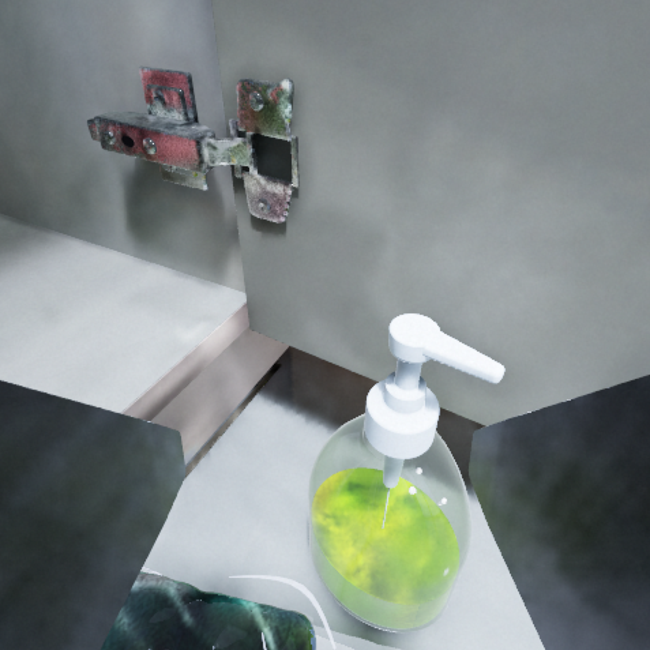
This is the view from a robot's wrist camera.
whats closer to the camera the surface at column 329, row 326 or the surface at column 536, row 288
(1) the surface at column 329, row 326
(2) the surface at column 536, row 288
(2)
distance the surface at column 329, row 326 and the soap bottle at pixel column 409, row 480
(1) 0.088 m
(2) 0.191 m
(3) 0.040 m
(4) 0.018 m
(1)
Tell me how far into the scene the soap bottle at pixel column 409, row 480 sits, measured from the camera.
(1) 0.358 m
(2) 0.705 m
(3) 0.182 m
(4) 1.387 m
(3)
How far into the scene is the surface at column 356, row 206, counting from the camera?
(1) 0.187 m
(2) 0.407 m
(1)
